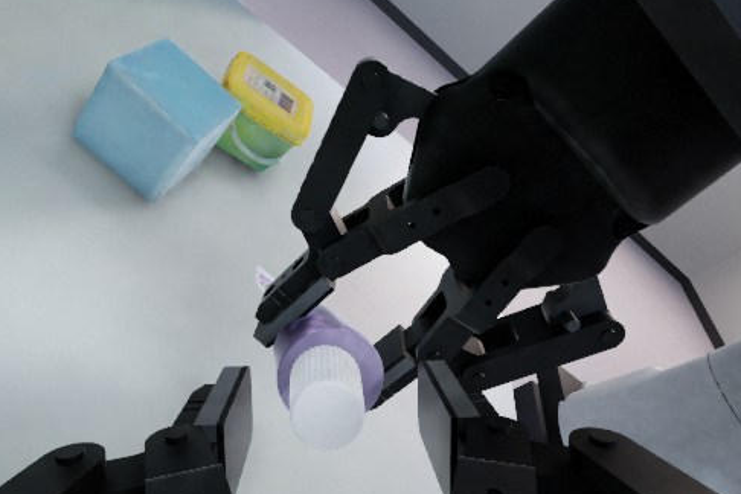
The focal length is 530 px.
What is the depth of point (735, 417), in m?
0.422
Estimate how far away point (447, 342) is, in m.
0.191
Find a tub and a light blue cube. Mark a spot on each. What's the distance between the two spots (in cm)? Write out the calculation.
Tub: at (263, 142), depth ≈ 44.4 cm
Light blue cube: at (134, 105), depth ≈ 33.2 cm
Offset across the image ≈ 6.4 cm
Depth offset = 44.4 − 33.2 = 11.2 cm
Distance = √(offset across the image² + depth offset²) = √(6.4² + 11.2²) = 12.9 cm
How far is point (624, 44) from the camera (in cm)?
13.7
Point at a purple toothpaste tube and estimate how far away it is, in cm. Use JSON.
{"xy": [330, 322], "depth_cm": 18.3}
